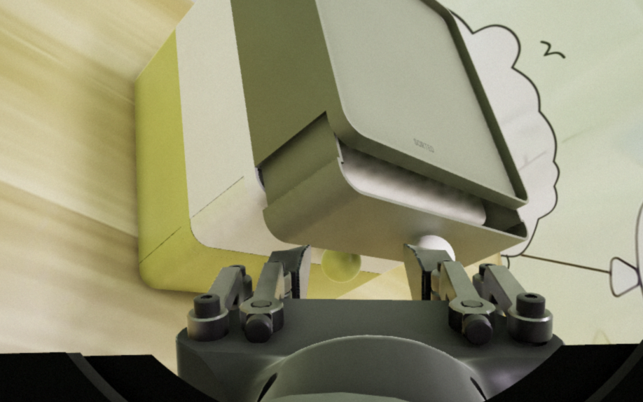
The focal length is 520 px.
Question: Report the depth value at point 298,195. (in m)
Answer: 0.267m

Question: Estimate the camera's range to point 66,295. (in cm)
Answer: 33.6cm

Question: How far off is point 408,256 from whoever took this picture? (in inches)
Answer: 8.6in

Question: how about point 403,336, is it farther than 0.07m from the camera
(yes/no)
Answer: Yes

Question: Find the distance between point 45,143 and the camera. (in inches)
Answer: 14.7in

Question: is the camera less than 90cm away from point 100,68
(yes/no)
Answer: Yes

